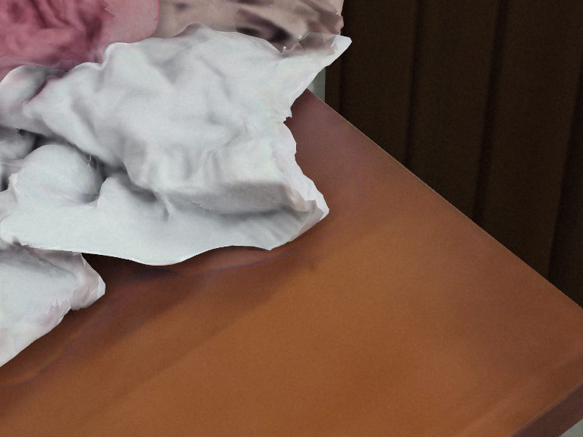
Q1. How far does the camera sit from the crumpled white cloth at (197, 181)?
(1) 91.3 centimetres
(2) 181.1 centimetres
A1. (1)

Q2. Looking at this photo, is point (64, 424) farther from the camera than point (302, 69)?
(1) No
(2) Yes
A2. (1)

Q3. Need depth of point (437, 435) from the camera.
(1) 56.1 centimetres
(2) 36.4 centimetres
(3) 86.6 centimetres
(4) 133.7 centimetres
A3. (3)

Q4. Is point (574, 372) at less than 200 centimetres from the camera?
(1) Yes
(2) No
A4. (1)

